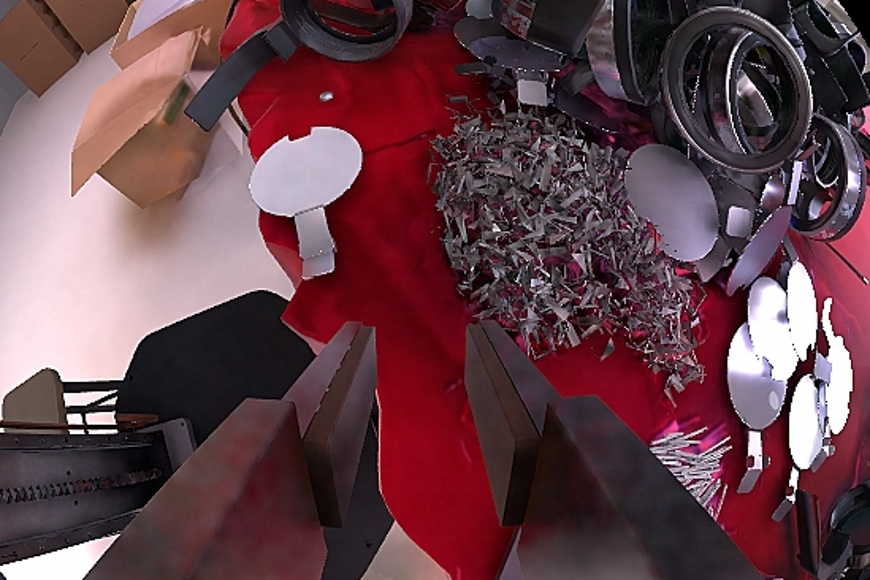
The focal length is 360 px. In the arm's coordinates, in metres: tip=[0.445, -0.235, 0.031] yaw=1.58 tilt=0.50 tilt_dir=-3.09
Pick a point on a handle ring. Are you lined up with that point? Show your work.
Handle ring: at (314, 27)
Spot straight below the gripper: (423, 371)
Offset right in the image ≈ -0.063 m
Offset up in the image ≈ 0.199 m
Image right, in the arm's axes = (cos(yaw), sin(yaw)) = (cos(1.58), sin(1.58)) = (-0.009, 1.000)
Image up, in the arm's axes = (-sin(yaw), cos(yaw)) = (-1.000, -0.009)
Move = offset right × image right + offset up × image up = -0.063 × (-0.009, 1.000) + 0.199 × (-1.000, -0.009) = (-0.198, -0.065) m
New position = tip + move = (0.445, -0.235) + (-0.198, -0.065) = (0.247, -0.300) m
Distance to move = √((-0.198)² + (-0.065)²) = 0.208 m
Lined up (within 0.02 m)? 0.208 ≥ 0.02, so no
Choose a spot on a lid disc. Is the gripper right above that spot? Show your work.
Lid disc: at (281, 189)
Spot straight below the gripper: (423, 371)
Offset right in the image ≈ -0.064 m
Offset up in the image ≈ 0.081 m
Image right, in the arm's axes = (cos(yaw), sin(yaw)) = (cos(1.58), sin(1.58)) = (-0.009, 1.000)
Image up, in the arm's axes = (-sin(yaw), cos(yaw)) = (-1.000, -0.009)
Move = offset right × image right + offset up × image up = -0.064 × (-0.009, 1.000) + 0.081 × (-1.000, -0.009) = (-0.080, -0.065) m
New position = tip + move = (0.445, -0.235) + (-0.080, -0.065) = (0.365, -0.300) m
Distance to move = √((-0.080)² + (-0.065)²) = 0.103 m
Lined up (within 0.02 m)? 0.103 ≥ 0.02, so no
